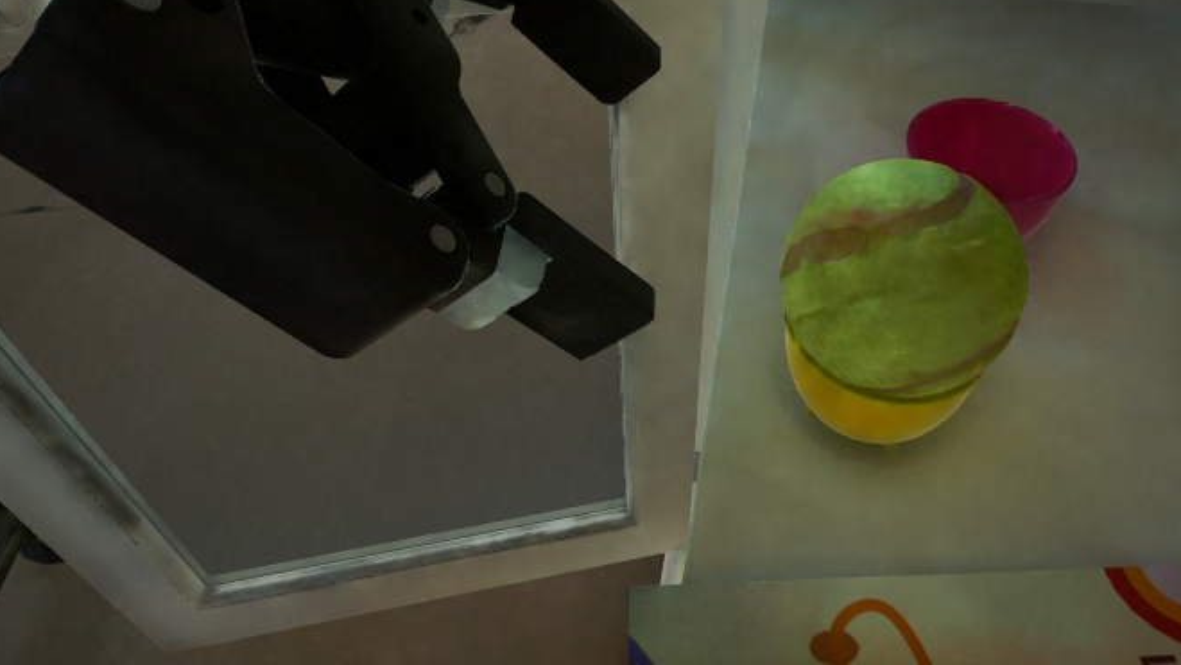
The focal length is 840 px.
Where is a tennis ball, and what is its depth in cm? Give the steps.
Pixel: (902, 303)
Opposite edges: (779, 276), (1028, 276)
Size in pixels = 1028 - 779 = 249 px
Actual size ≈ 6.1 cm
Depth = focal length · actual size / size in pixels = 840 · 6.1 / 249 = 20.6 cm
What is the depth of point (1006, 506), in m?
0.236
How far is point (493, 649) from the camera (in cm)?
86.9
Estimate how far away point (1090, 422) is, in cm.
25.6
